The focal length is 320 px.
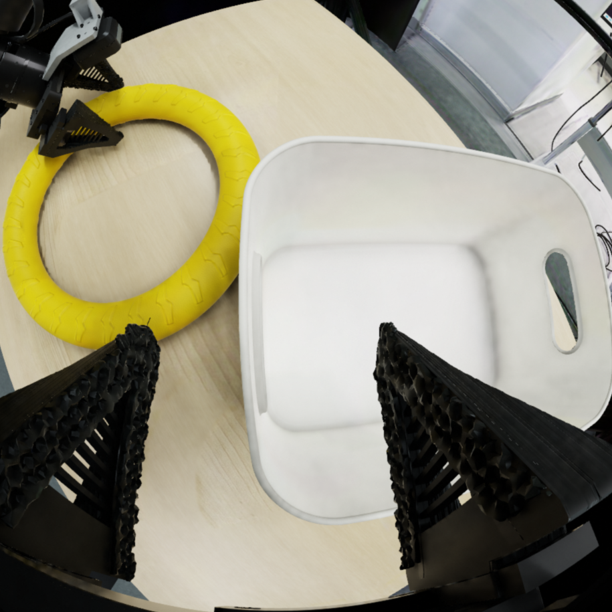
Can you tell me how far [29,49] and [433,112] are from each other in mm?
472

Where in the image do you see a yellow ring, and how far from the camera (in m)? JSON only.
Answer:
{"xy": [233, 152], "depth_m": 0.245}

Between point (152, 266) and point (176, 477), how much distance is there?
19.3 centimetres

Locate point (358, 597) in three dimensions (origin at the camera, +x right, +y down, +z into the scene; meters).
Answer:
(0.060, 0.320, 0.240)

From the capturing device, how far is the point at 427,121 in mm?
335

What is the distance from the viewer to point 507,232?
257 millimetres

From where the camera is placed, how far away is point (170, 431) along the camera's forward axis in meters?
0.244

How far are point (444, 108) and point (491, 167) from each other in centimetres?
131.3

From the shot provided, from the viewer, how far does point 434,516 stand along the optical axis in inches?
2.71

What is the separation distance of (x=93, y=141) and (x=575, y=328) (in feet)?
5.447

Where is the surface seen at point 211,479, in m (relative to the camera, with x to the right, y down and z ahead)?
(-0.080, 0.155, 0.243)

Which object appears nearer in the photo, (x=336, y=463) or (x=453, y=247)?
(x=336, y=463)

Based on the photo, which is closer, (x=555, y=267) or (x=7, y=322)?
(x=7, y=322)

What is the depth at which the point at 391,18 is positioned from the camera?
980 millimetres

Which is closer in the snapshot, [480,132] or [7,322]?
[7,322]

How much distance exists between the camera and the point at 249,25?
325 millimetres

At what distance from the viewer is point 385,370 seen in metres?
0.090

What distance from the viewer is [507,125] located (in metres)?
1.173
